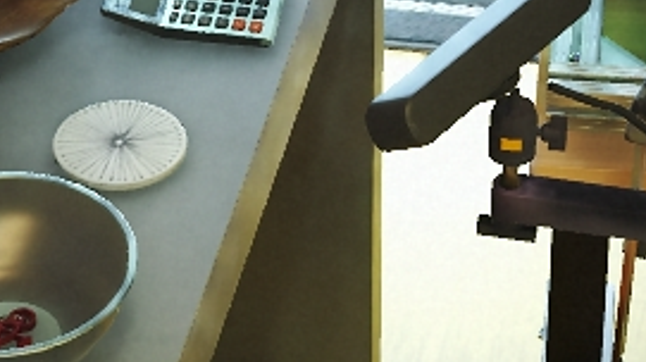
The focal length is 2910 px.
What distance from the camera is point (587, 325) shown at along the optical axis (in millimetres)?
2634

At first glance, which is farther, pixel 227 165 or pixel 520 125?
pixel 227 165

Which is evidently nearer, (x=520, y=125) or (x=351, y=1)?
(x=520, y=125)

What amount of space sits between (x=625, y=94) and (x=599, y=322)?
47.0 cm

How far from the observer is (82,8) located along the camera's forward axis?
239.6 centimetres

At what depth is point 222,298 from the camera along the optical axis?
2205 mm

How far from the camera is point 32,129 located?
2.273m

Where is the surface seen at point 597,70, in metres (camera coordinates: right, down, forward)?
(0.209, -0.084, 2.225)

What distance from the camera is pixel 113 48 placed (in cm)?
235.3

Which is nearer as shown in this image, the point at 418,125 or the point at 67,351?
the point at 418,125

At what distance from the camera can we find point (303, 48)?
240.9 cm

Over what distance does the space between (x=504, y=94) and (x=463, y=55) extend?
1.58 inches

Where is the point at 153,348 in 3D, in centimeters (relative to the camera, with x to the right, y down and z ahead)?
(-12.1, 12.0, 208.1)

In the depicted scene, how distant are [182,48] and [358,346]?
2.525 ft

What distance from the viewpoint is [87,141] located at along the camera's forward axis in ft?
7.376

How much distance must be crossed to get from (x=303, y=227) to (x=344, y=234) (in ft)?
0.138

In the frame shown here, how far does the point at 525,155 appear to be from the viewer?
1.638 m
